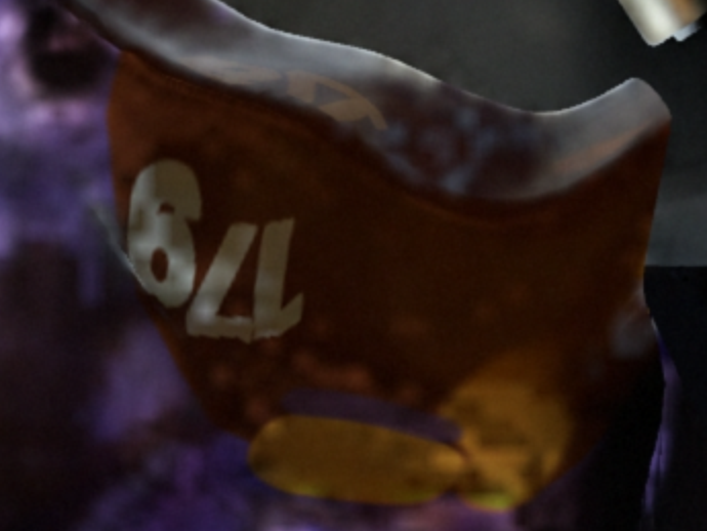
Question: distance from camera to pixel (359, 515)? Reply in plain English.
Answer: Roughly 8.5 centimetres from the viewpoint.

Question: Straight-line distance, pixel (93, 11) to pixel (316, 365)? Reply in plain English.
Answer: It's about 2.6 centimetres.

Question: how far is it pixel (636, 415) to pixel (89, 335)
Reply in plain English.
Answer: Best guess: 3.4 centimetres.

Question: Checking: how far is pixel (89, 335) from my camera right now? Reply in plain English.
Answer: Looks like 8.5 centimetres.

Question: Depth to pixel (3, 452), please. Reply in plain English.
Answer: Close to 8.8 centimetres.

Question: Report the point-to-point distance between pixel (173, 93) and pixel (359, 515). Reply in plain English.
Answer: About 2.7 centimetres.

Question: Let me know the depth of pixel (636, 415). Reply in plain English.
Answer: The depth is 8.9 centimetres.

